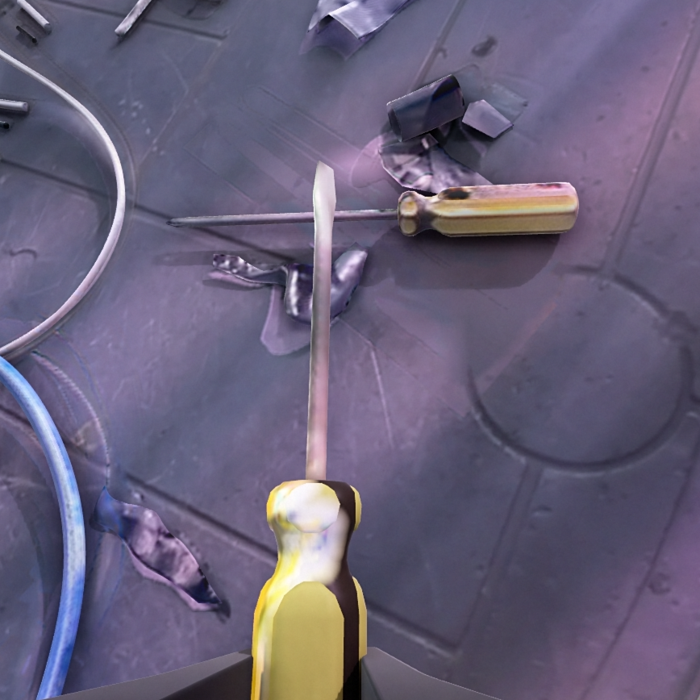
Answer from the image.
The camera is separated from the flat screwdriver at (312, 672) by 7.4 cm.
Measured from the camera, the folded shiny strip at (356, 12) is 24.5 cm away.
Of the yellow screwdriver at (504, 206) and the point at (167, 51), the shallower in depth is the yellow screwdriver at (504, 206).
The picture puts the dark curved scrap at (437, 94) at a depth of 20.6 cm.
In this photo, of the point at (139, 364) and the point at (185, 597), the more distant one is the point at (139, 364).
